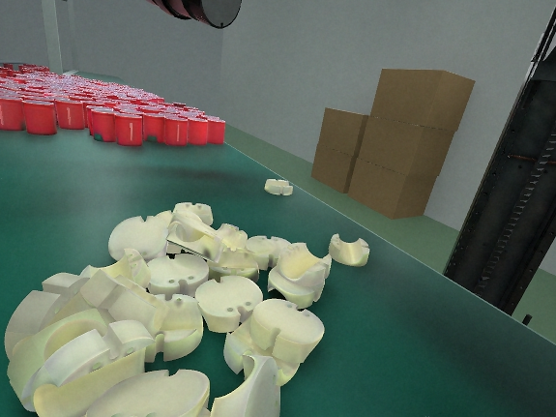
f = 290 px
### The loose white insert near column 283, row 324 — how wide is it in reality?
0.026 m

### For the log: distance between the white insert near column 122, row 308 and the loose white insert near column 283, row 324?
0.054 m

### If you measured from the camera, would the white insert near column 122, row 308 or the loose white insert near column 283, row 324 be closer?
The white insert

